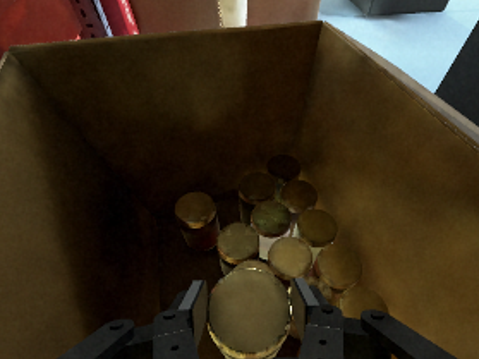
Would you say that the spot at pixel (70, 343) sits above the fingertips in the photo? No.
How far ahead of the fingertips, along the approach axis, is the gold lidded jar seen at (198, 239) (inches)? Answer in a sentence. Along where the gripper points, the separation between its tips and the gold lidded jar seen at (198, 239) is 7.8 in.
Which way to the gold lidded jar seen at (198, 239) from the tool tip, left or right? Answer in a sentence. The gold lidded jar seen at (198, 239) is positioned to the gripper's left.
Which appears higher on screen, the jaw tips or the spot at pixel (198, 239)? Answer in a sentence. In the camera image, the spot at pixel (198, 239) appears higher than the jaw tips.
